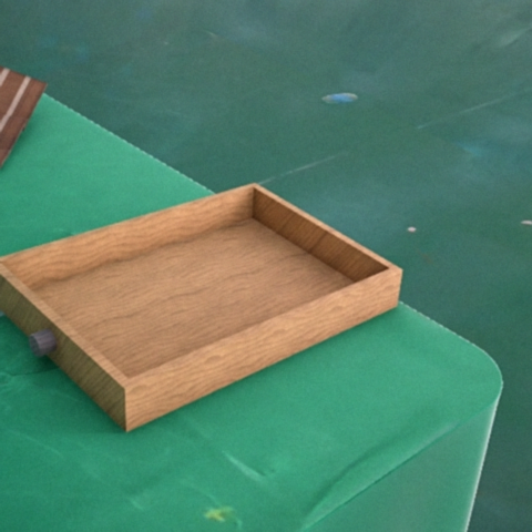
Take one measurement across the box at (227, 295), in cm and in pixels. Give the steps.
True size ≈ 30.5 cm
Edges: (33, 353), (374, 253)
Size in the image = √((374 − 33)² + (353 − 253)²) = 355 px
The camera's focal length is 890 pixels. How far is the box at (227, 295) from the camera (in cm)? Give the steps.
Distance from the camera = focal length × true size ÷ size in the image = 890 × 30.5 ÷ 355 = 76.5 cm
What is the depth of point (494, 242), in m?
2.387
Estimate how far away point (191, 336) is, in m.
0.732
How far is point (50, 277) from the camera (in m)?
0.775
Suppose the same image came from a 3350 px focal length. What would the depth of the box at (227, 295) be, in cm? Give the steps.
Distance from the camera = focal length × true size ÷ size in the image = 3350 × 30.5 ÷ 355 = 287.8 cm
